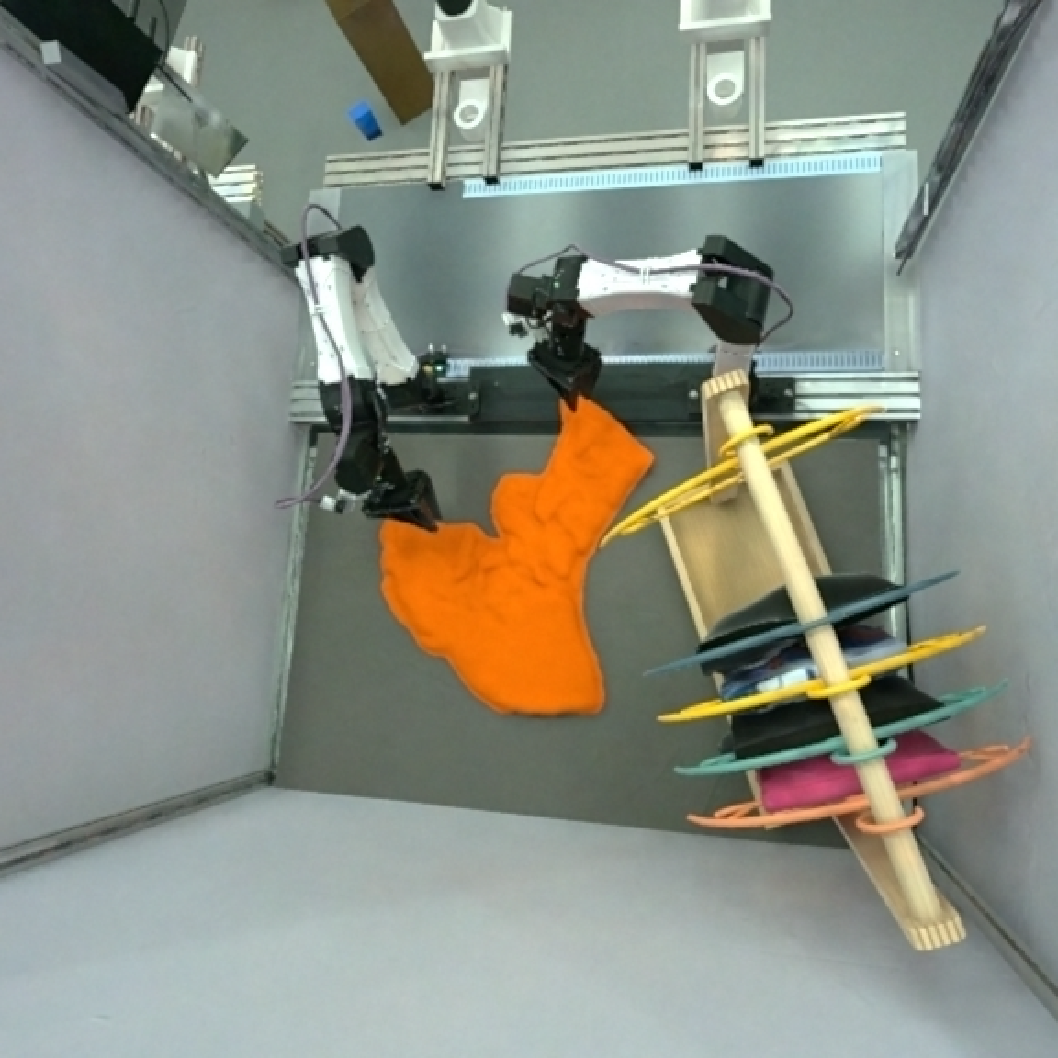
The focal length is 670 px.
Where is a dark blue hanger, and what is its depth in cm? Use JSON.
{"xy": [845, 610], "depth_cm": 70.4}
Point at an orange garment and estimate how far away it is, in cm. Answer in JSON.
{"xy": [562, 517], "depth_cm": 125.9}
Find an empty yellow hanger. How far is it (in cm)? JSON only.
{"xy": [630, 520], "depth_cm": 79.4}
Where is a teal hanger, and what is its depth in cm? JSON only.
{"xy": [790, 755], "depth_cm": 69.6}
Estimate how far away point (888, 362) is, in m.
1.224
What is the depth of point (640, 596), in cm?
123.7
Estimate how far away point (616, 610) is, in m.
1.240
